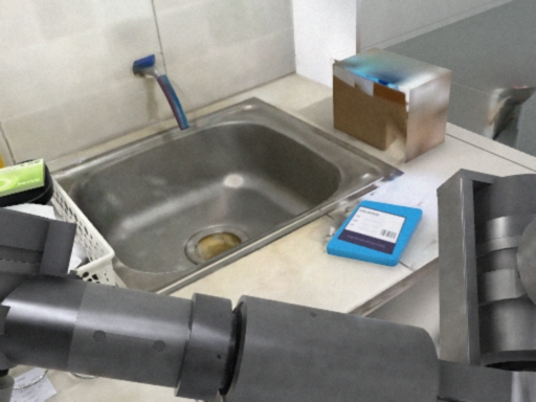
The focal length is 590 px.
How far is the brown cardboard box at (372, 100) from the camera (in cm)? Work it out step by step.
Actual size ≈ 19.6 cm
Endpoints: (332, 88), (446, 122)
Apparent size = sqrt((446 - 332)^2 + (122 - 88)^2) = 119 px
Distance = focal length * actual size / apparent size = 590 * 19.6 / 119 = 97.2 cm
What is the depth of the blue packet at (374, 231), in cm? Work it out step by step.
Actual size ≈ 9.2 cm
Endpoints: (342, 225), (411, 238)
Apparent size = sqrt((411 - 342)^2 + (238 - 225)^2) = 70 px
Distance = focal length * actual size / apparent size = 590 * 9.2 / 70 = 77.5 cm
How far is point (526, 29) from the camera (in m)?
1.437
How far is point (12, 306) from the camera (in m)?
0.270
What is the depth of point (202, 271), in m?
0.758
